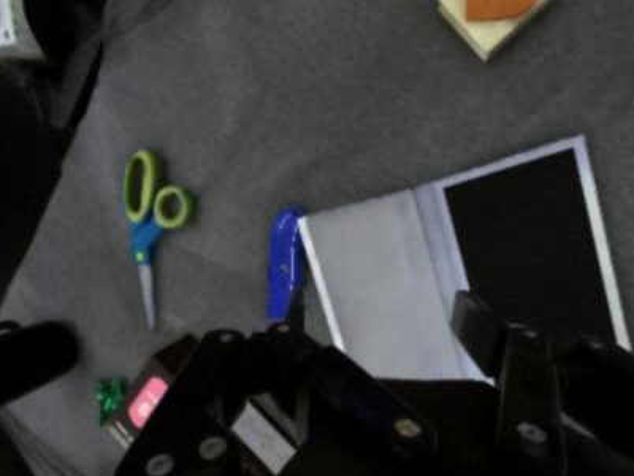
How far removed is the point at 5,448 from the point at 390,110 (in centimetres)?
154.1

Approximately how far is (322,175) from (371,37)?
0.111 meters

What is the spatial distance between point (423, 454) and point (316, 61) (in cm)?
30.3

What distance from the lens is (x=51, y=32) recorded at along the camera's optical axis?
0.381 metres

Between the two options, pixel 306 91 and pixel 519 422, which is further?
pixel 306 91

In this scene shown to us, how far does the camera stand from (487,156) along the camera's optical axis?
265 millimetres

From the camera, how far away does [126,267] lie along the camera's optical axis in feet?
1.336

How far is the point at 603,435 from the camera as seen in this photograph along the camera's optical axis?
4.00 inches

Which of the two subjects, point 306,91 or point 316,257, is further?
point 306,91

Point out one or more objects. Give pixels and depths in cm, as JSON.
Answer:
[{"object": "black mug", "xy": [18, 356], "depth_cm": 38.5}, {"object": "cream block", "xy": [503, 0], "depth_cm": 23.3}]

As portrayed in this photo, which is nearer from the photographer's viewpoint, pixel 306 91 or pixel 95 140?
pixel 306 91

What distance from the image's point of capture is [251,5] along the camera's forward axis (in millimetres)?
315

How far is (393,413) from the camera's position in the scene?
0.234 ft

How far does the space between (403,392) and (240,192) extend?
0.933 feet

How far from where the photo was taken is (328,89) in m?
0.300

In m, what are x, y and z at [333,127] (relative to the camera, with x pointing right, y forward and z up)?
(0.014, 0.302, 0.091)

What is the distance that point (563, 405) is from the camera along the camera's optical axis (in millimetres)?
115

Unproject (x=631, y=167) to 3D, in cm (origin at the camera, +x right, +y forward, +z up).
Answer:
(21.0, 23.6, 4.5)
